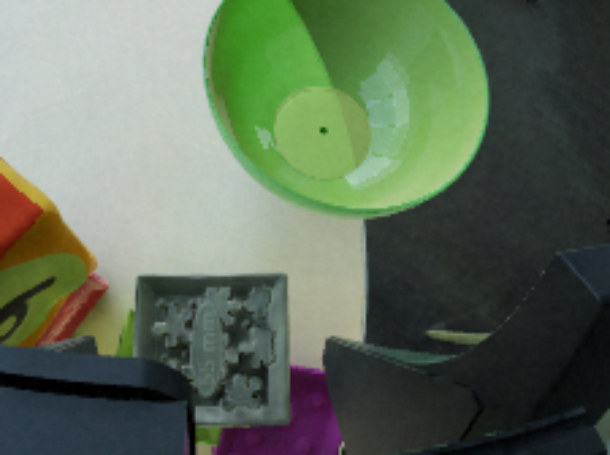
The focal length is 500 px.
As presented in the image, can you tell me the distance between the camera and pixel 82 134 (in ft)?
0.95

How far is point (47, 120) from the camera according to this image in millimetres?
287

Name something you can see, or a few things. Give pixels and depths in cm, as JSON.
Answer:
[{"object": "green bowl", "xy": [386, 120], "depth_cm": 31.7}, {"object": "grey block", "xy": [229, 326], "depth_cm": 17.3}]

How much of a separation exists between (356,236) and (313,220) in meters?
0.03

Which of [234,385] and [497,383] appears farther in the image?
[234,385]

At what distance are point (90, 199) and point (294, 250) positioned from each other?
126 mm

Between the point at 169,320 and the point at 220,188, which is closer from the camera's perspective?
the point at 169,320

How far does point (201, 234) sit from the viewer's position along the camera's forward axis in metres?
0.29

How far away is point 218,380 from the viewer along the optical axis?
0.550ft

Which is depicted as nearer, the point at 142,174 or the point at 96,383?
the point at 96,383

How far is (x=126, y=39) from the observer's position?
310 mm

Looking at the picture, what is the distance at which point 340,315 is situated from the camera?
29.2 cm

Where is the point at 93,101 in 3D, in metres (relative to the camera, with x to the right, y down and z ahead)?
(-0.138, -0.080, 0.296)

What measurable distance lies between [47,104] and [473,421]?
0.31m

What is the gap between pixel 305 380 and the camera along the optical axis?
0.751 feet

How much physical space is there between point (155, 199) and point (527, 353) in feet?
0.84

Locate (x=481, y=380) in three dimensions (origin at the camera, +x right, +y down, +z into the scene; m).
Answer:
(0.028, 0.025, 0.075)

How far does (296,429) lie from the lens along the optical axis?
0.734 ft
